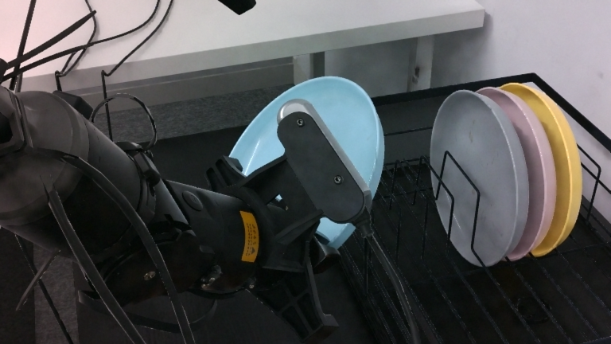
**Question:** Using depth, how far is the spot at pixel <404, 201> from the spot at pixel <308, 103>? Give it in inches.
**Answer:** The distance is about 18.1 inches.

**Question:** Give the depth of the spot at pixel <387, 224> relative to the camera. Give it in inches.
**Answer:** That's 35.6 inches.

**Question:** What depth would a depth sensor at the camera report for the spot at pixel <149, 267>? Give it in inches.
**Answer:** 15.1 inches or so.

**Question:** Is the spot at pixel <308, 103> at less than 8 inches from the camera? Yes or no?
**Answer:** No

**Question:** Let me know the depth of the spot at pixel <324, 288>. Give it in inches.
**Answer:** The spot at pixel <324, 288> sits about 33.0 inches away.

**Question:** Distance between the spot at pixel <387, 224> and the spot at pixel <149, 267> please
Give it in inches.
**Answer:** roughly 21.6 inches

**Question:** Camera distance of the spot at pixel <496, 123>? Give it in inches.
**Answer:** Roughly 31.0 inches from the viewpoint.

